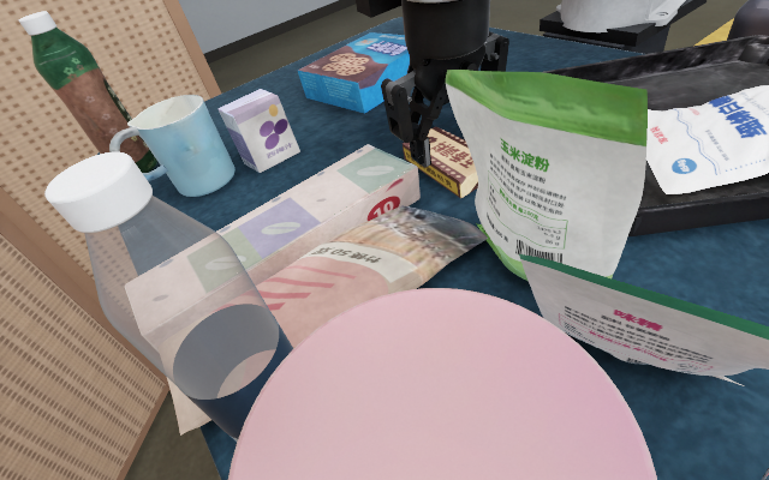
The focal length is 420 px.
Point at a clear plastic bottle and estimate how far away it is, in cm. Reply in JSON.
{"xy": [195, 286], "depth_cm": 16.8}
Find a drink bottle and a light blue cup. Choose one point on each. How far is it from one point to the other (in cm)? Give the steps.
Drink bottle: at (85, 79), depth ≈ 51.3 cm
Light blue cup: at (196, 144), depth ≈ 49.4 cm
Difference across the image ≈ 16.7 cm
Depth difference = 51.3 - 49.4 = 1.9 cm
Straight-line distance = √(difference across the image² + depth difference²) = √(16.7² + 1.9²) = 16.8 cm
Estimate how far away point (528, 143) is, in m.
0.249
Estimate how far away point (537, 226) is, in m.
0.275
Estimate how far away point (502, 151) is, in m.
0.276
